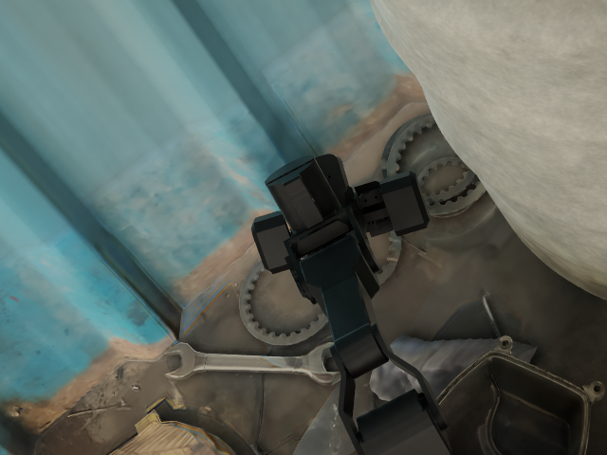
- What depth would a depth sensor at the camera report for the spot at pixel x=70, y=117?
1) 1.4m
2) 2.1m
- 2
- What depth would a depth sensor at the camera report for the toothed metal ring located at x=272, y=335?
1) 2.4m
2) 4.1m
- 1
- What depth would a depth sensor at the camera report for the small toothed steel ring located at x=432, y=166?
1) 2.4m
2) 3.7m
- 1
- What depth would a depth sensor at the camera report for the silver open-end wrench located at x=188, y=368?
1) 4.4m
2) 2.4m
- 2
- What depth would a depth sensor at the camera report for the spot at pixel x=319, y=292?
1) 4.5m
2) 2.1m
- 2
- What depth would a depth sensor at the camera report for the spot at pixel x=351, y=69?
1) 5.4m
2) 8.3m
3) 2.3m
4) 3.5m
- 3
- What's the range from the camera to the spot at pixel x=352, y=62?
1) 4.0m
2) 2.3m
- 2
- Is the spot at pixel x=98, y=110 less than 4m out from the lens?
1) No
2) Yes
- 2
